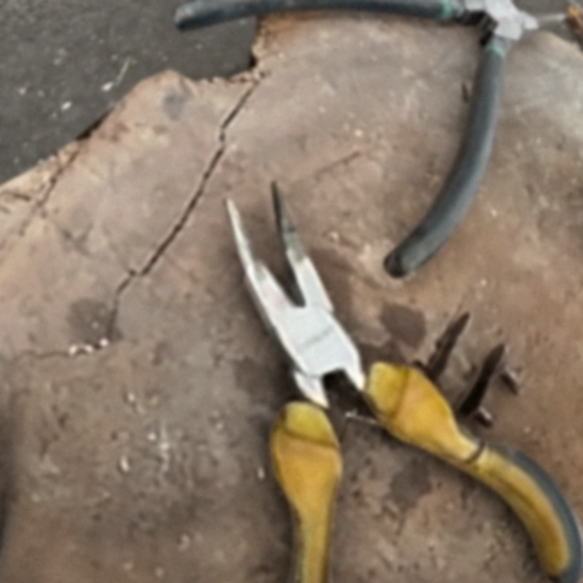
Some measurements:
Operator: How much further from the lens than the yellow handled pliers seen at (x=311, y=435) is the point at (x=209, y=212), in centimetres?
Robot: roughly 2.1 cm
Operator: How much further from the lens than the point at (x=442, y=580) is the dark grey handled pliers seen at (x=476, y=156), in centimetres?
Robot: roughly 2.1 cm
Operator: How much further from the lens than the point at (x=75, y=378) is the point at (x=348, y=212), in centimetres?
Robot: roughly 2.3 cm
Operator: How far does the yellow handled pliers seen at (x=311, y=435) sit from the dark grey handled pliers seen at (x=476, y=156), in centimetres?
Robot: roughly 8.3 cm
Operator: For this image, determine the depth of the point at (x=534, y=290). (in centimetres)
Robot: roughly 12.7 cm
